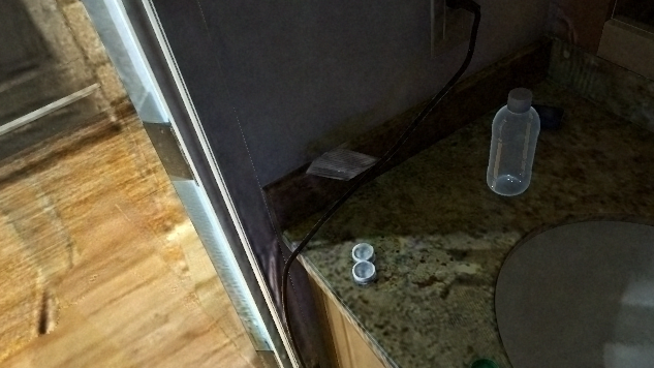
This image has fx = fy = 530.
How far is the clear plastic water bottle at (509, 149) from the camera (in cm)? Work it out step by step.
True size ≈ 5.5 cm
Edges: (490, 148), (533, 152)
Size in pixels = √((533 − 490)² + (152 − 148)²) = 43 px
Distance = focal length × true size / size in pixels = 530 × 5.5 / 43 = 67.8 cm
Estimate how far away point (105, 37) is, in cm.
70.8
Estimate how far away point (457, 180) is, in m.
0.810
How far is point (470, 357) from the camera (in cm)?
62.0
